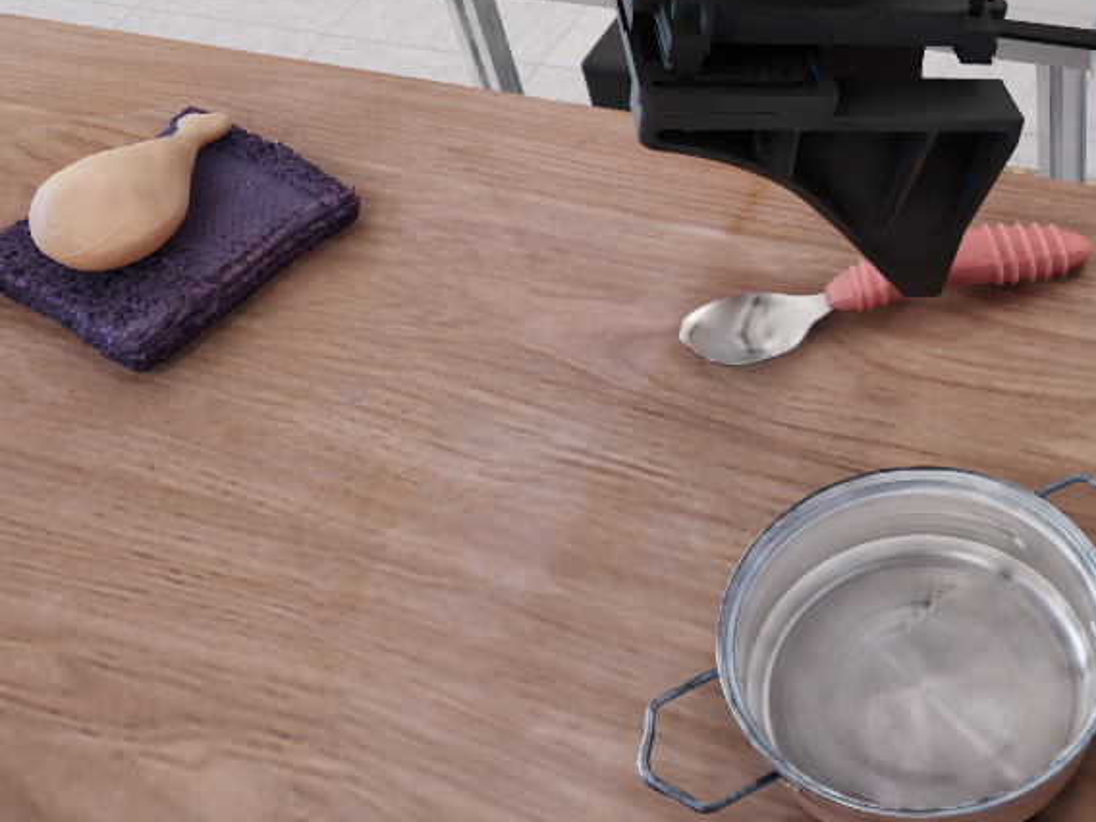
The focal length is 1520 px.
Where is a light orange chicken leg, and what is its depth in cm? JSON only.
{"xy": [101, 203], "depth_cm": 52.3}
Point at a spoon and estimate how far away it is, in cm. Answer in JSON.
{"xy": [761, 315], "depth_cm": 50.1}
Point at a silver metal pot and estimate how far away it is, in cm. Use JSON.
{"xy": [921, 599], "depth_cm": 41.4}
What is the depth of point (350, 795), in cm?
39.6
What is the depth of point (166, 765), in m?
0.411
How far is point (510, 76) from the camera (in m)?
0.899
